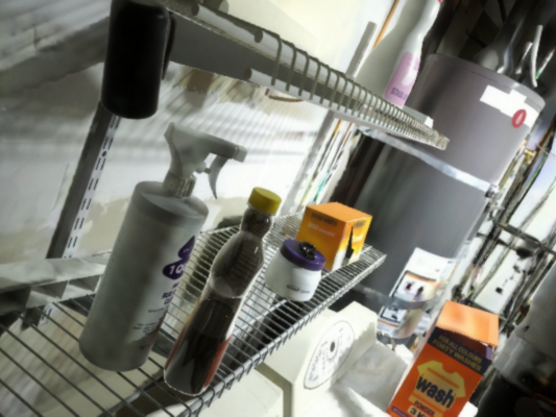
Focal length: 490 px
The scene depth at pixel (x=104, y=97) is 14.2 inches.
From the viewpoint of this photo, the black cylinder at (x=130, y=62) is 13.4 inches away.
In this image, the depth of the orange box at (x=331, y=229) is roughly 43.0 inches.
Looking through the camera, pixel (x=102, y=124) is about 26.6 inches away.
In this image, the depth of pixel (x=163, y=138) is roughly 32.4 inches.
